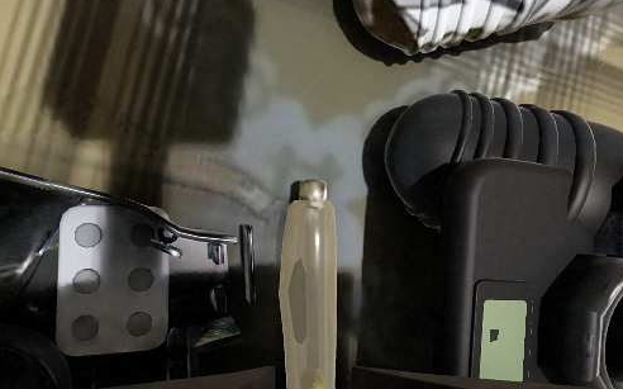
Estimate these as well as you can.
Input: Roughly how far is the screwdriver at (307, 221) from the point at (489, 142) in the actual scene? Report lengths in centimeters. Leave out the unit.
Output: 4.6
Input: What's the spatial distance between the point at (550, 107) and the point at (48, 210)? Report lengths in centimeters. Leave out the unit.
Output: 15.3
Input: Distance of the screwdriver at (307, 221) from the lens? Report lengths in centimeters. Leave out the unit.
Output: 10.2
